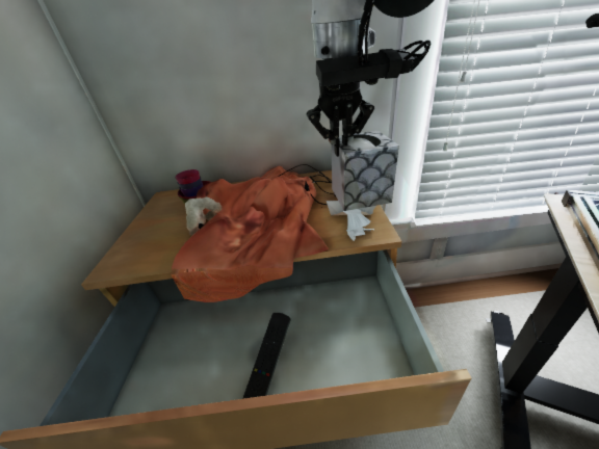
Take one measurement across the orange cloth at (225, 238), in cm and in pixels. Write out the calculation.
Physical span: about 35.3 cm
Opposite edges: (180, 249), (306, 221)
Apparent span = sqrt((306 - 180)^2 + (249 - 221)^2) = 129 px
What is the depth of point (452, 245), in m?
1.401
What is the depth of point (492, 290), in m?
1.451
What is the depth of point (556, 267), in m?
1.533
